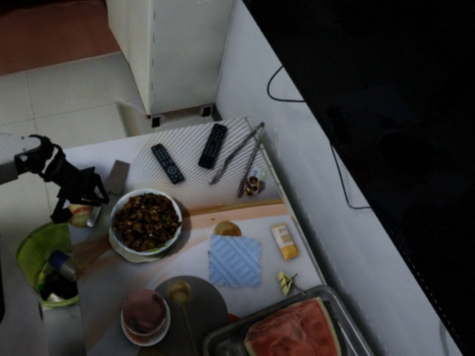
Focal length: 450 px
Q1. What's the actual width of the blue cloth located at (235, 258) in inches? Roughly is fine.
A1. 5in

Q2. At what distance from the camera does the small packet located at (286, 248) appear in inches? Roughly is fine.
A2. 45in

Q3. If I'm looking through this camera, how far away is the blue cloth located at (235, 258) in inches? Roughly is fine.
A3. 45in

